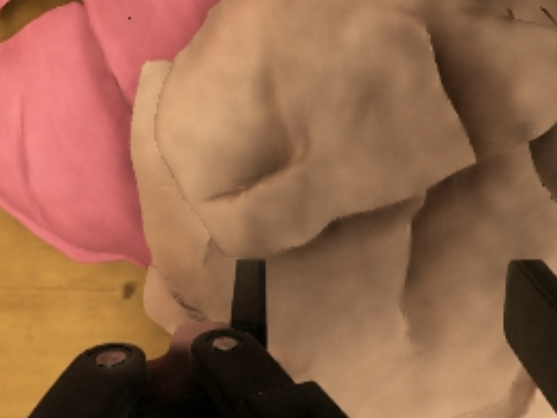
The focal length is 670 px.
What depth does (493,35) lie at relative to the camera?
0.161 meters

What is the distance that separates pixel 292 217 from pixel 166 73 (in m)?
0.059

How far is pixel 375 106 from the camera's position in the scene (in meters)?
0.168

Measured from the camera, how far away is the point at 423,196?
18.1cm

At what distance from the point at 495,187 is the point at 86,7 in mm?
131

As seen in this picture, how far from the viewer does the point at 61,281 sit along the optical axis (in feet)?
0.886

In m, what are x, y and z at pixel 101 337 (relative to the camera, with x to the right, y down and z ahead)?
(-0.072, 0.052, 0.279)

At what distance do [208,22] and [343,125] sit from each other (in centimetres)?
5.3

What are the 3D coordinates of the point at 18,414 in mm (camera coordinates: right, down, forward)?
(-110, 86, 290)

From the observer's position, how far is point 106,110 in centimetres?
21.7

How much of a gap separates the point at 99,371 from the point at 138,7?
0.117 m

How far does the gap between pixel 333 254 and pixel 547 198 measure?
5.8cm

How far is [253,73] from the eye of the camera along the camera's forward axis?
0.175m

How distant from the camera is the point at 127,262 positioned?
26.8 cm

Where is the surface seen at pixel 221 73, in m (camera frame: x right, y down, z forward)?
(-0.016, -0.037, 0.181)

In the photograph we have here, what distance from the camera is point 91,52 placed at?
21.4 cm

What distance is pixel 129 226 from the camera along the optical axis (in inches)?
9.39

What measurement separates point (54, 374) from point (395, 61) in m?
0.200
